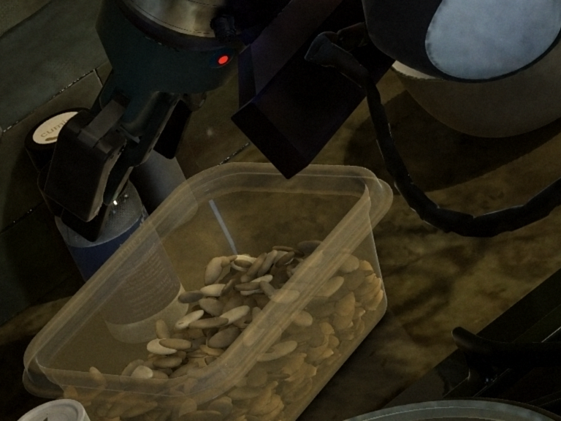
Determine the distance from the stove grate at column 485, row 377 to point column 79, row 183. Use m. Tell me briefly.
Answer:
The distance is about 0.22 m.
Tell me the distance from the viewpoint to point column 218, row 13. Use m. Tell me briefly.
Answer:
Roughly 1.37 m.
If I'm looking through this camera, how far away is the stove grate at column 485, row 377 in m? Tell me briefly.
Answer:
The depth is 1.36 m.
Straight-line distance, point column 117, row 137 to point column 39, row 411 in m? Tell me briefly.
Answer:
The distance is about 0.14 m.
